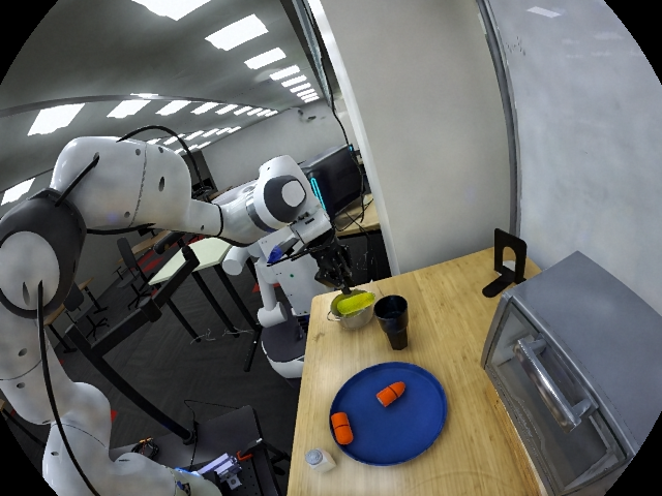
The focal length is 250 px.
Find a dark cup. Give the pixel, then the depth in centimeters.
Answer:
(384, 310), 58.3 centimeters

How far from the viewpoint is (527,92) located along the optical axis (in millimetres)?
460

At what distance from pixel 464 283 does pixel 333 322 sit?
0.414 m

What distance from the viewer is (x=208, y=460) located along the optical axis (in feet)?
1.587

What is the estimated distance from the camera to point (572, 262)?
28.4cm

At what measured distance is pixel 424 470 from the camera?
0.306 meters

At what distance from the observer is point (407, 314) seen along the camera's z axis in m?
0.523

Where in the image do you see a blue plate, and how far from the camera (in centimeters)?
(380, 442), 38.5 centimeters

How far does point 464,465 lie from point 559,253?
61.6cm

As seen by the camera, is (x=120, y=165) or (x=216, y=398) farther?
(x=216, y=398)

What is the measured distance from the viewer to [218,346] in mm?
2041

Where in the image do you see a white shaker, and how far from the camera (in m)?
(323, 461), 0.339 m

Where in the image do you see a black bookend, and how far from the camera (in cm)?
(517, 274), 57.3 cm

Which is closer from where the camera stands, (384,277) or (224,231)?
(224,231)

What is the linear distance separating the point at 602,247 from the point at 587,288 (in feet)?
0.959

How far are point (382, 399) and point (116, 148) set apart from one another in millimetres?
588

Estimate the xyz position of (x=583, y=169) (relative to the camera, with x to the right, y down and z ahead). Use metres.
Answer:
(0.592, -0.183, 0.362)

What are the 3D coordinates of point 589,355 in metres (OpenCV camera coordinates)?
(0.300, 0.125, 0.165)

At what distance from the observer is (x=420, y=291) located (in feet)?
2.383

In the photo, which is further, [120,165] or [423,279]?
[423,279]

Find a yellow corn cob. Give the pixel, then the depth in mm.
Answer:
(355,303), 674 mm

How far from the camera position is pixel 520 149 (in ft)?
1.958
